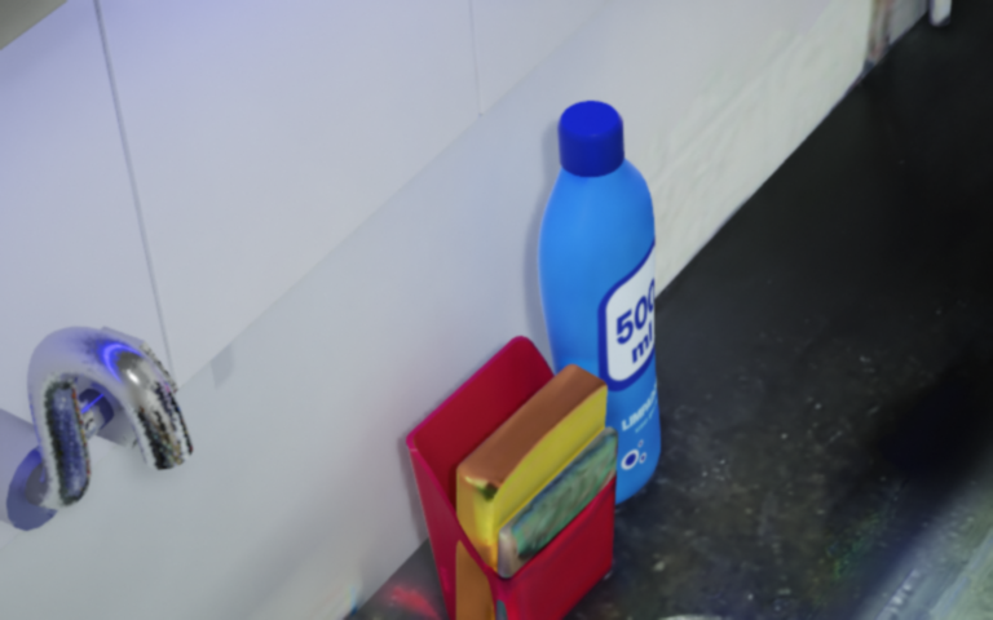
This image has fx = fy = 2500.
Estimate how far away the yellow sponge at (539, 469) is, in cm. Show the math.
Physical size ≈ 8.3 cm
Edges: (468, 536), (606, 407)
Apparent size = √((606 - 468)² + (536 - 407)²) = 189 px
Distance from the camera = focal length · physical size / apparent size = 2500 · 8.3 / 189 = 109.8 cm
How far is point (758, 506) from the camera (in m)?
1.164
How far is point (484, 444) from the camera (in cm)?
104.7
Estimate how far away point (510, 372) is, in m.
1.099
